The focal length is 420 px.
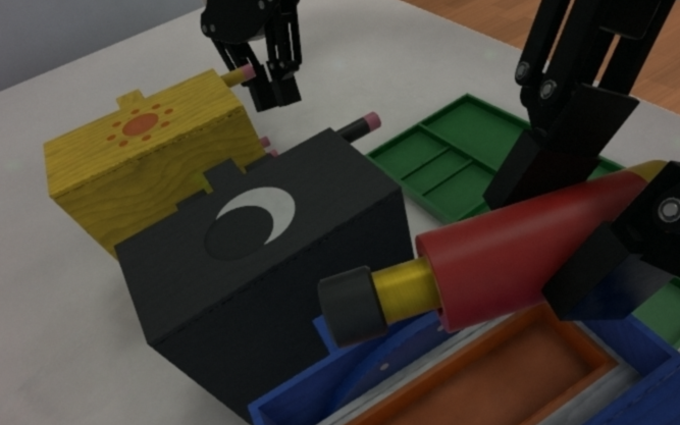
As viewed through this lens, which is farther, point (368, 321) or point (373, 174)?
point (373, 174)

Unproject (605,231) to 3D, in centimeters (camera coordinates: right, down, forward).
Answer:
(4.6, 0.4, 7.0)

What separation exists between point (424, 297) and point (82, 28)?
73.3 cm

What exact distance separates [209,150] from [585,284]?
206 mm

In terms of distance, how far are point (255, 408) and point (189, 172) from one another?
0.512 ft

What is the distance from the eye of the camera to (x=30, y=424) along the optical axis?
24.7 cm

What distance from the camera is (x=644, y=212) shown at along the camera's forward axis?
67mm

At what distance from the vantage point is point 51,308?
310 mm

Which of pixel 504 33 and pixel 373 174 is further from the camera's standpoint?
pixel 504 33

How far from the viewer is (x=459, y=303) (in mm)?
82

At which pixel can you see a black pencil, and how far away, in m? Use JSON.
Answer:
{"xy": [360, 127], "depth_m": 0.209}

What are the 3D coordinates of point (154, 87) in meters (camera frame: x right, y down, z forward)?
(-0.214, -0.143, 0.535)

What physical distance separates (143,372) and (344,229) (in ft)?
0.573

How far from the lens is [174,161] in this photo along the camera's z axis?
233mm

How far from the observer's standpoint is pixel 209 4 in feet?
1.109

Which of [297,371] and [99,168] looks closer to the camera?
[297,371]

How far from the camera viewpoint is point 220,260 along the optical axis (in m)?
0.154

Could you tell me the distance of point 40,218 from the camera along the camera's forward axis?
39.4 centimetres
